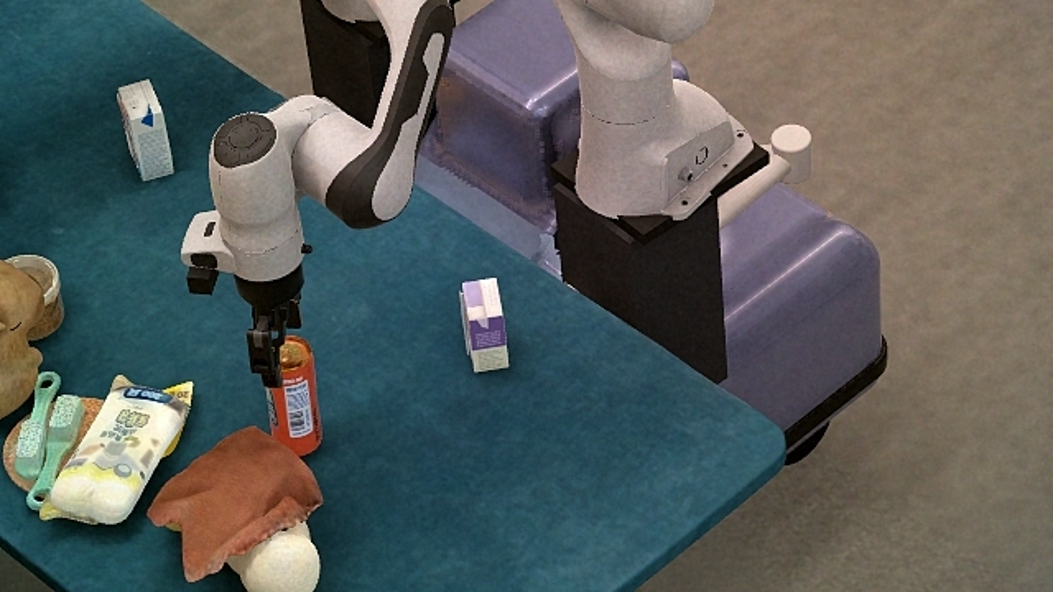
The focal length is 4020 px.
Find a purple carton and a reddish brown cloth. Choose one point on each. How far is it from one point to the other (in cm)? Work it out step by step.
Purple carton: at (477, 305), depth ≈ 459.9 cm
Reddish brown cloth: at (216, 508), depth ≈ 440.0 cm
Offset in the image plane ≈ 36.1 cm
Depth offset = 459.9 - 440.0 = 19.9 cm
Total distance = √(offset in the image plane² + depth offset²) = √(36.1² + 19.9²) = 41.2 cm
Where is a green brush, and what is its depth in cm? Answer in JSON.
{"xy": [30, 469], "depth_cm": 456.6}
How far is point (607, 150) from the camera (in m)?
4.737
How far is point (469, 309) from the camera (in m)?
4.594
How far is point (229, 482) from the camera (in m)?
4.419
